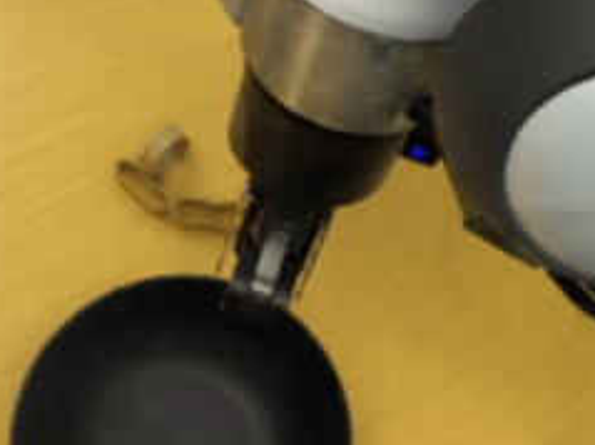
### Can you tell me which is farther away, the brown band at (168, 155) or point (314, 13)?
The brown band at (168, 155).

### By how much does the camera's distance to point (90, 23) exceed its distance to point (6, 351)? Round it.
~10 cm.

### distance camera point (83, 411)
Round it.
~52 cm.

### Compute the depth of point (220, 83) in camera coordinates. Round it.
~64 cm.

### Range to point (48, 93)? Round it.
~61 cm.

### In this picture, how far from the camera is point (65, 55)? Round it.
~62 cm.

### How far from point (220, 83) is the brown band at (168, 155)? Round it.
~7 cm.

